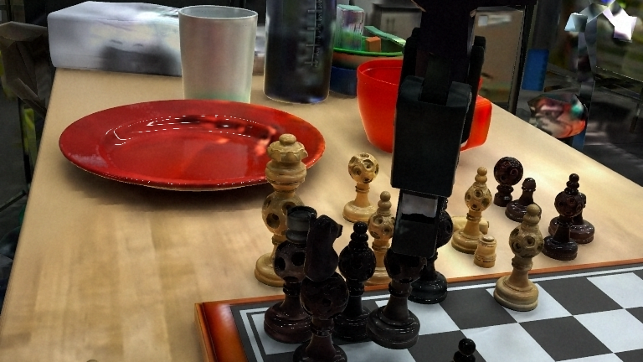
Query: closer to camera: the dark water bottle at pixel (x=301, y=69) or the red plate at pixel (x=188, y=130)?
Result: The red plate.
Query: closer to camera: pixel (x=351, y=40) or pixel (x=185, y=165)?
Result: Pixel (x=185, y=165).
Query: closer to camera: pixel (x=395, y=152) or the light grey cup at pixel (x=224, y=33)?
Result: Pixel (x=395, y=152).
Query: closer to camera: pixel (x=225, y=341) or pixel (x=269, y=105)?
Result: Pixel (x=225, y=341).
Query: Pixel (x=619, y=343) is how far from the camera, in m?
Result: 0.416 m.
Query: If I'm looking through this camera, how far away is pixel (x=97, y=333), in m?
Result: 0.425 m.
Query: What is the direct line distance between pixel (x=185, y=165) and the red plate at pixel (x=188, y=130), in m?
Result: 0.112 m.
